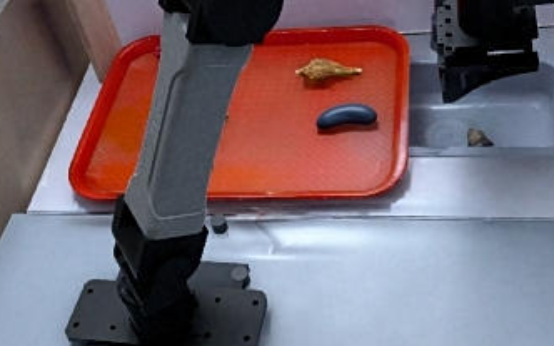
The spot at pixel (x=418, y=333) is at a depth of 78.8 cm.
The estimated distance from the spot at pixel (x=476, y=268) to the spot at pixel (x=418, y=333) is 9.7 cm.
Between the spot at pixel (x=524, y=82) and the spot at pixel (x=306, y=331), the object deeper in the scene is the spot at pixel (x=524, y=82).
